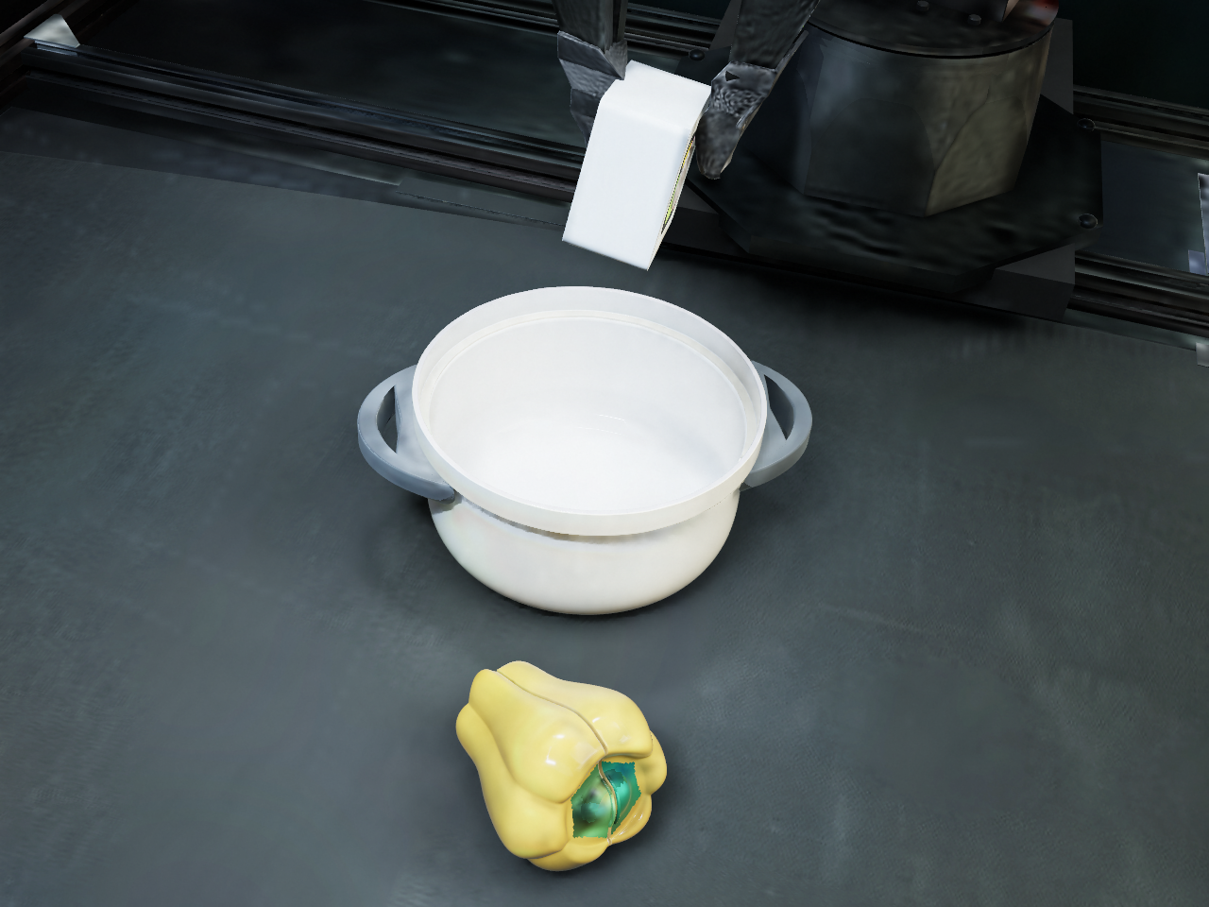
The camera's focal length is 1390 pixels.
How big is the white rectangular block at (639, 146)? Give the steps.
Real span ≈ 5.0 cm
Edge pixels: (605, 256), (664, 70)
Span in pixels = √((664 − 605)² + (256 − 70)²) = 195 px
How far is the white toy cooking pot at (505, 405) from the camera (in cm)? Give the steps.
Real span ≈ 12.3 cm
Edge pixels: (449, 324), (718, 552)
Span in pixels = √((718 − 449)² + (552 − 324)²) = 353 px
Distance = focal length × real span ÷ span in pixels = 1390 × 12.3 ÷ 353 = 48.4 cm
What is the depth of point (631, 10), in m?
0.782
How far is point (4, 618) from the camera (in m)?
0.444
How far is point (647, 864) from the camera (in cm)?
39.5
